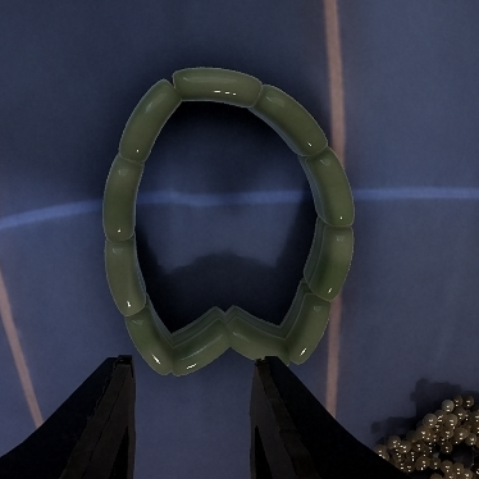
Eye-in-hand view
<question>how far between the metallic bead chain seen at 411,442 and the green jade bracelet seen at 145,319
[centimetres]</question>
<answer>10.1 cm</answer>
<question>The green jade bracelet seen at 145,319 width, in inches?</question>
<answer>2.1 in</answer>
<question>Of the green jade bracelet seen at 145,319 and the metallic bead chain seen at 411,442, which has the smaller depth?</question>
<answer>The green jade bracelet</answer>
